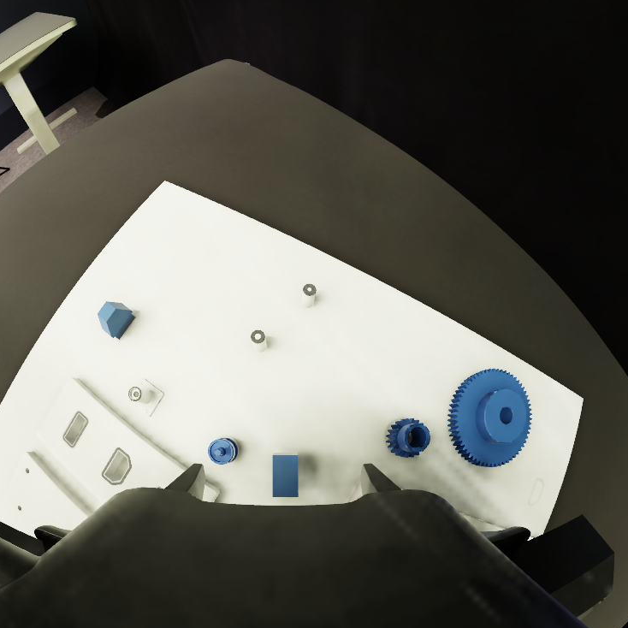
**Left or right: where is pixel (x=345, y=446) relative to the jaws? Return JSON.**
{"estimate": "right"}

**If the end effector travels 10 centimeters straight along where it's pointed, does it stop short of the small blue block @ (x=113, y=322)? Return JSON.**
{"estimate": false}

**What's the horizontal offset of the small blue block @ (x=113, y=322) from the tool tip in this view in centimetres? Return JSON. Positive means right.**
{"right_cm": -10.1}

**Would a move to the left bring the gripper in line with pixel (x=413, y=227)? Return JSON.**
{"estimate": false}

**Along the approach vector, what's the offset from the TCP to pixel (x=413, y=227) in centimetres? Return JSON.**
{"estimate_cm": 13.1}

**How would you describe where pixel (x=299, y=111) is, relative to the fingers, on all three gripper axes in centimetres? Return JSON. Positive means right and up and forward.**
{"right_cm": 1.6, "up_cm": 22.5, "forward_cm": 21.8}

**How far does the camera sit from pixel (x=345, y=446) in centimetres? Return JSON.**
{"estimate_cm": 16.7}

